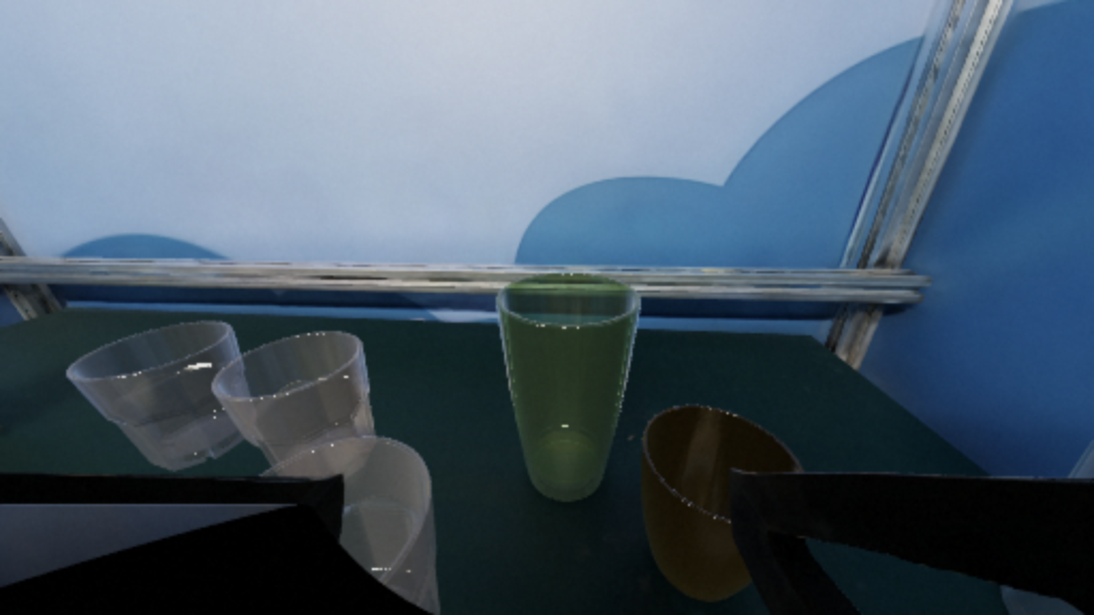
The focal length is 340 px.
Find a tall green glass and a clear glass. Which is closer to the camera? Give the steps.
Tall green glass: at (560, 366), depth ≈ 17.2 cm
Clear glass: at (131, 383), depth ≈ 22.0 cm
Comparison: 17.2 < 22.0
Closer to the camera: tall green glass
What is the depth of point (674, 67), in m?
0.36
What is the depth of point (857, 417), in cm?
30.1
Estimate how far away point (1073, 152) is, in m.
0.26
